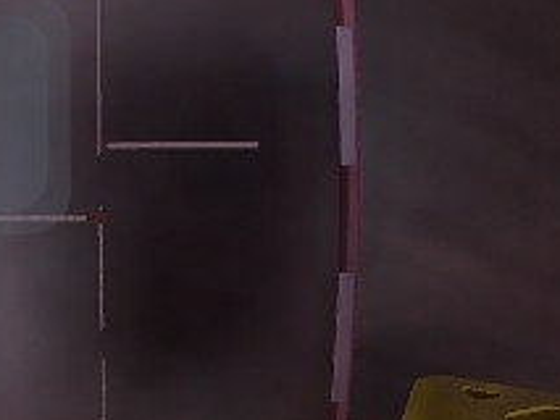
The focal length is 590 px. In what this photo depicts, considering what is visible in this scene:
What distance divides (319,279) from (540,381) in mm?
100

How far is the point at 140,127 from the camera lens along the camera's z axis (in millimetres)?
78

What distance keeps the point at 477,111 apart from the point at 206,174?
84 millimetres

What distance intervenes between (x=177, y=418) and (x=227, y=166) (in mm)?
38

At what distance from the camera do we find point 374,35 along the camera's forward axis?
0.130 meters

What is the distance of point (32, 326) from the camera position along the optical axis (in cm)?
7.6

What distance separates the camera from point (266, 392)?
0.085m

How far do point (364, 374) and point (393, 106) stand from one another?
0.203 ft

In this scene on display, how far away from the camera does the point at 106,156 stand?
0.252 ft

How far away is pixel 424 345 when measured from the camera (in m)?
0.139

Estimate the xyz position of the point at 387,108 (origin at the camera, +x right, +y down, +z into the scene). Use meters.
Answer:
(0.025, -0.022, 0.132)

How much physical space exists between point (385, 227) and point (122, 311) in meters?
0.072

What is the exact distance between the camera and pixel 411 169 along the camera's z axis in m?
0.134

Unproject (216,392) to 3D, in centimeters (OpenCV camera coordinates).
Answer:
(-0.8, 2.7, 8.3)

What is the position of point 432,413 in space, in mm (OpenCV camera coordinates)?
(27, 33, 93)

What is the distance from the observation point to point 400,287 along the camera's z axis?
0.136 m

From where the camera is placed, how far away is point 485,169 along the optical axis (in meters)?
0.139
